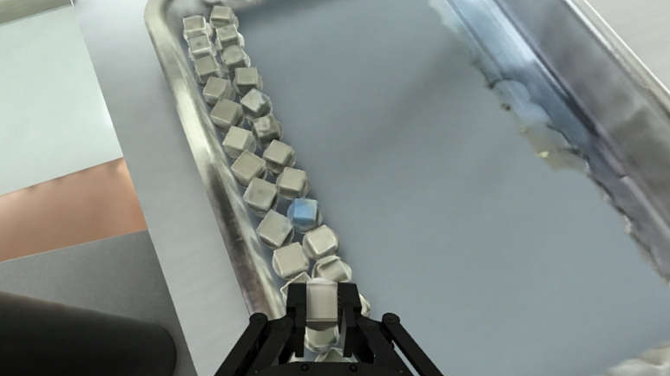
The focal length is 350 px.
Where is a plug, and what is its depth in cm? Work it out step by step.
Position in the image: (327, 237)
Endpoints: (304, 248), (338, 237)
Apparent span = √((338 - 304)² + (248 - 237)²) = 36 px
Actual span ≈ 2.6 cm
Depth = focal length · actual span / apparent span = 350 · 2.6 / 36 = 25.3 cm
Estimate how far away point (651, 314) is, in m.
0.250
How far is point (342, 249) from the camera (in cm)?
26.9
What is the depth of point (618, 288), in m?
0.257
